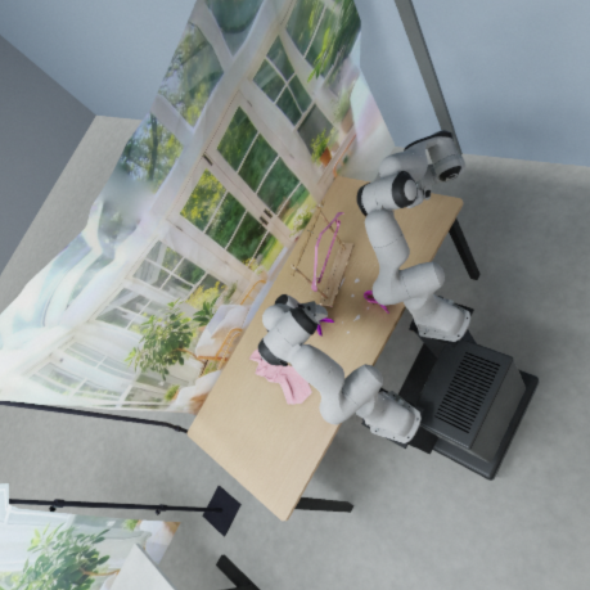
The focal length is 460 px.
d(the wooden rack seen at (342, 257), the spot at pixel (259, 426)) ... 3 feet
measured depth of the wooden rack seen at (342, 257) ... 7 feet
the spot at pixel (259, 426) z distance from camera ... 7 feet
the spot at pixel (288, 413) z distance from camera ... 7 feet
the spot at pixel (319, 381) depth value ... 5 feet
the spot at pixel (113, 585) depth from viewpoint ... 7 feet
